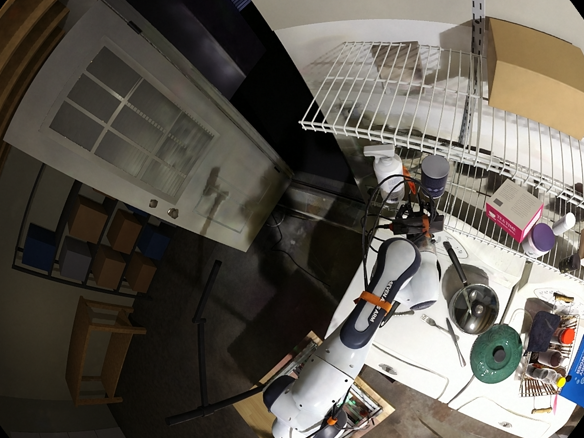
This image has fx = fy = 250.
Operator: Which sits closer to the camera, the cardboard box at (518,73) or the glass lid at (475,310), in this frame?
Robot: The cardboard box.
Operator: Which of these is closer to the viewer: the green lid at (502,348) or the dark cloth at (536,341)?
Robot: The dark cloth.
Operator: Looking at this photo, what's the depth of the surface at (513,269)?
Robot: About 659 mm.
